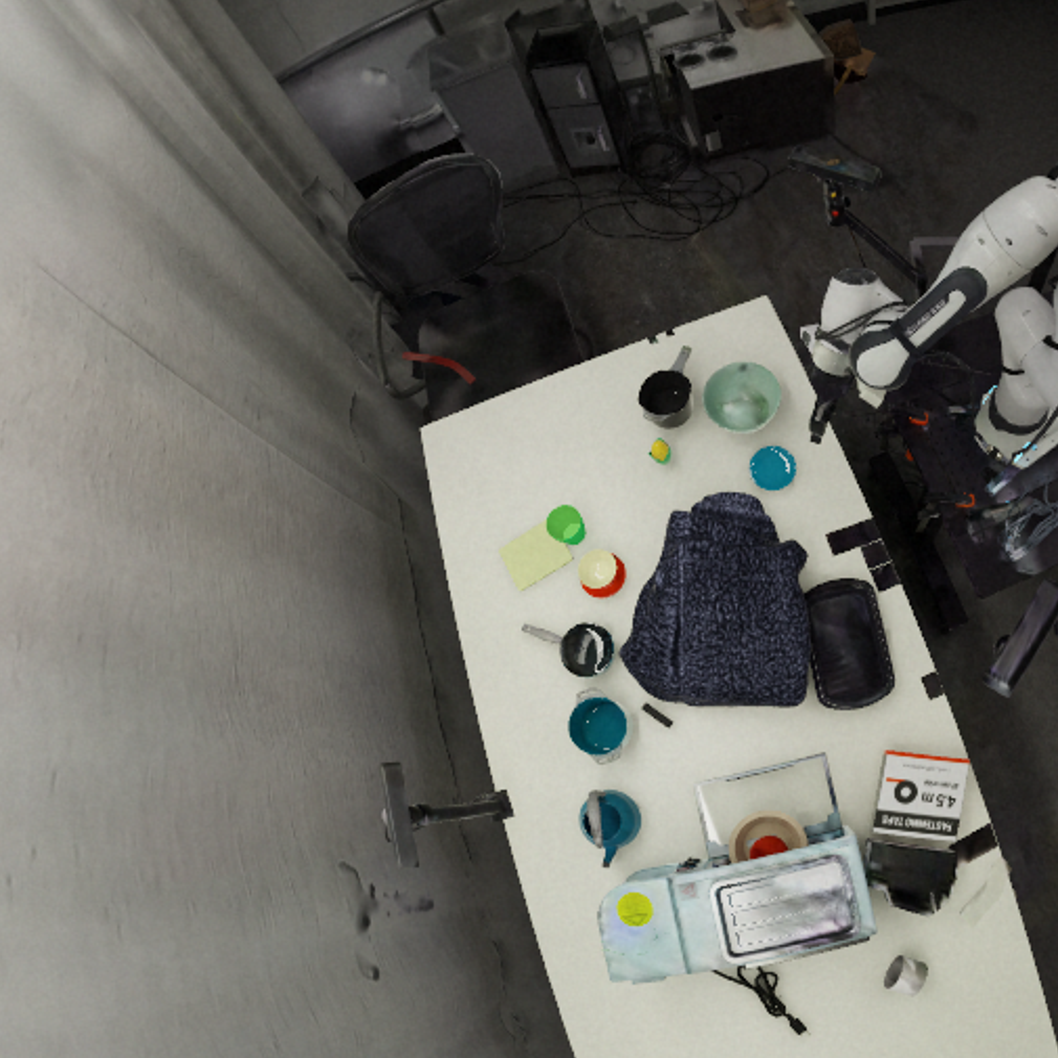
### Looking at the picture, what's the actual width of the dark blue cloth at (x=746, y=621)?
1 ft

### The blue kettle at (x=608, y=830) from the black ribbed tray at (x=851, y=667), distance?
2 ft

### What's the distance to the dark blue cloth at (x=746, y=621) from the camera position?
4 ft

